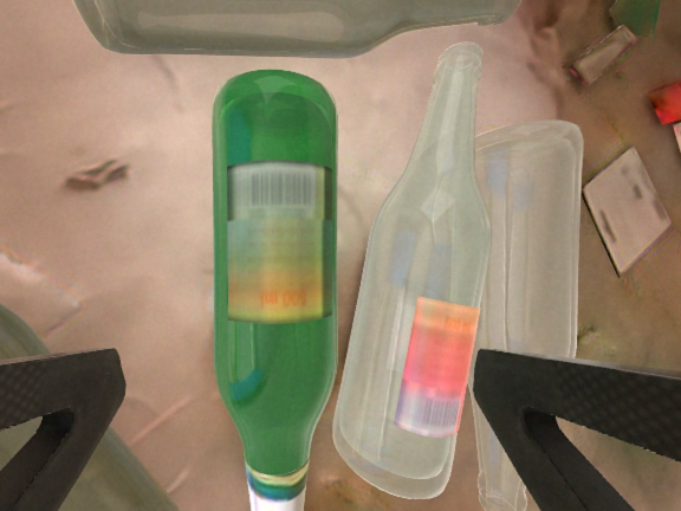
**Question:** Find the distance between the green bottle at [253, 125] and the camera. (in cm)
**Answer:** 11.4

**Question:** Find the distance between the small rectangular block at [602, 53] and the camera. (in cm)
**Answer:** 29.6

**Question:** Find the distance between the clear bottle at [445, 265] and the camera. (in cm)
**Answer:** 15.5

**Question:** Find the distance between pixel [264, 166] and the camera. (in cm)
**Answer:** 11.4

